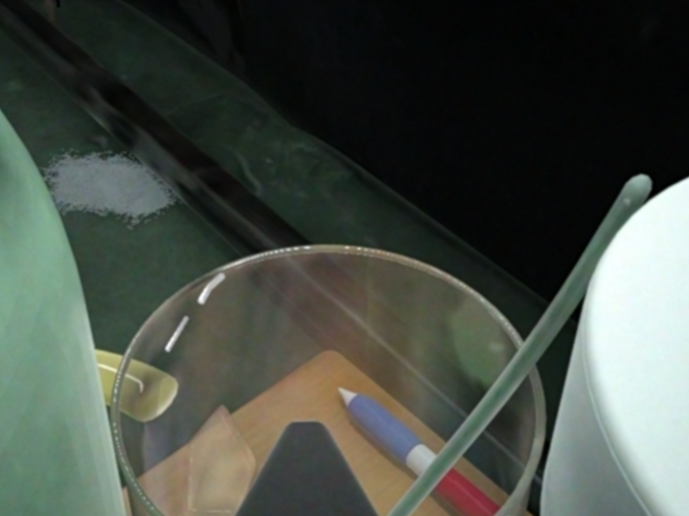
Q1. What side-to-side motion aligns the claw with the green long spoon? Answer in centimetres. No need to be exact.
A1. 4 cm right

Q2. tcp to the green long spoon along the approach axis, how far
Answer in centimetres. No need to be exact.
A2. around 2 cm

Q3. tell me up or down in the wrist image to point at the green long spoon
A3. up

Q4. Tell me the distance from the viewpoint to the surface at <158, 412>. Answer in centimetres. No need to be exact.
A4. around 18 cm

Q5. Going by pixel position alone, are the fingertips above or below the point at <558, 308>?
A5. below

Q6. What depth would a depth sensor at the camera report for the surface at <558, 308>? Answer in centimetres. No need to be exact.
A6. around 13 cm

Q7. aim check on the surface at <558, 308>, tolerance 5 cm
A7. yep

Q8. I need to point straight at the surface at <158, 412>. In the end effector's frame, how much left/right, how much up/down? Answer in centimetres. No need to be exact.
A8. 3 cm left; 4 cm down

